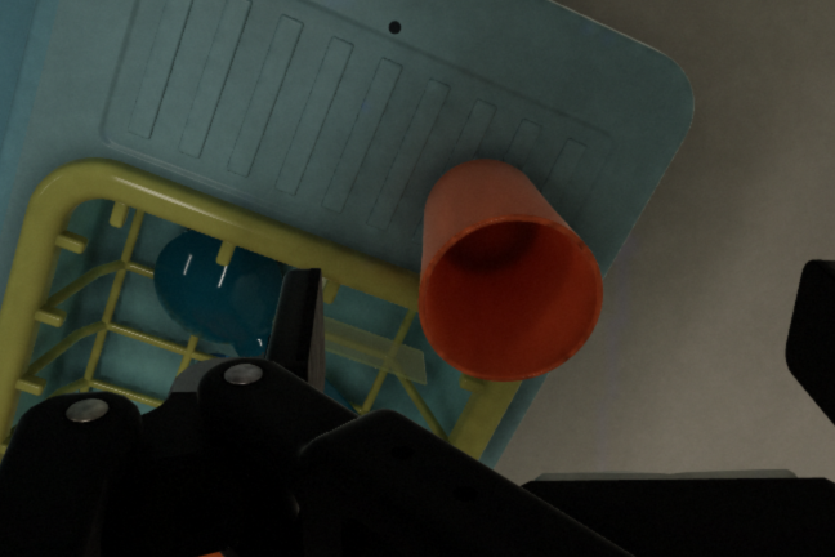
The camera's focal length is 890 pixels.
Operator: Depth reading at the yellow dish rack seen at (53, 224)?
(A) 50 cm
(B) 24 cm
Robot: B
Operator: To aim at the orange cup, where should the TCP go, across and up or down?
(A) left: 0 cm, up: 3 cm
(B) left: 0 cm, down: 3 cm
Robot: B
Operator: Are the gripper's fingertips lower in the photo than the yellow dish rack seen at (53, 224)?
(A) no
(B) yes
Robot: B
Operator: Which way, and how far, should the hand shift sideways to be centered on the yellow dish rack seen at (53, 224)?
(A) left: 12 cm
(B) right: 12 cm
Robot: A
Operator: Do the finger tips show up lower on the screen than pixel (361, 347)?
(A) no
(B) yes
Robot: A
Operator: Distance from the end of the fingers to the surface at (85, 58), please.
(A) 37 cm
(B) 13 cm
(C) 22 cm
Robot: B
